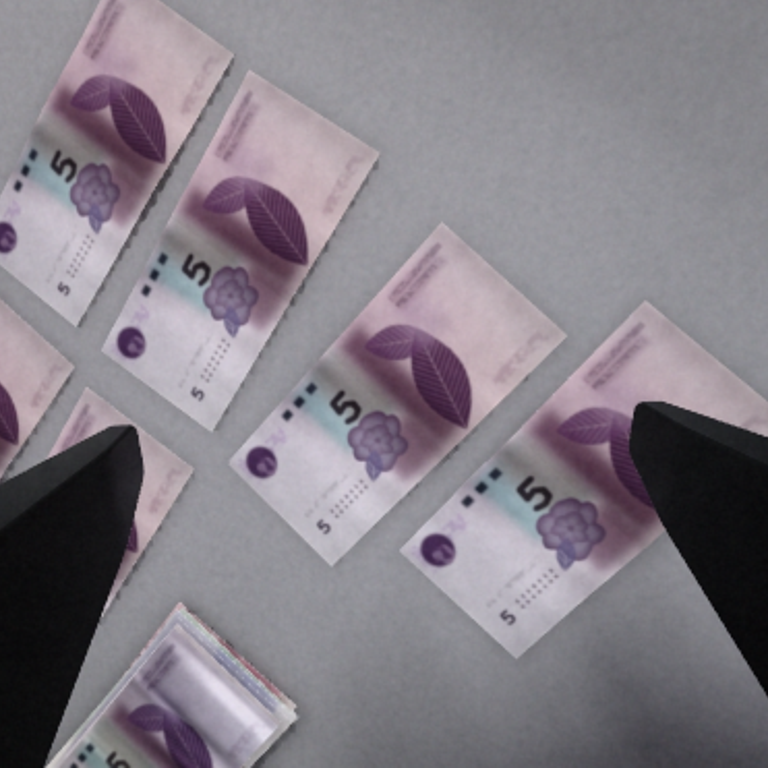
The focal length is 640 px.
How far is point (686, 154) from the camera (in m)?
0.21
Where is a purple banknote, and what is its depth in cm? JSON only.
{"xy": [508, 522], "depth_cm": 24.9}
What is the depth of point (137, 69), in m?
0.26
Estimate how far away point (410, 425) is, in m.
0.25
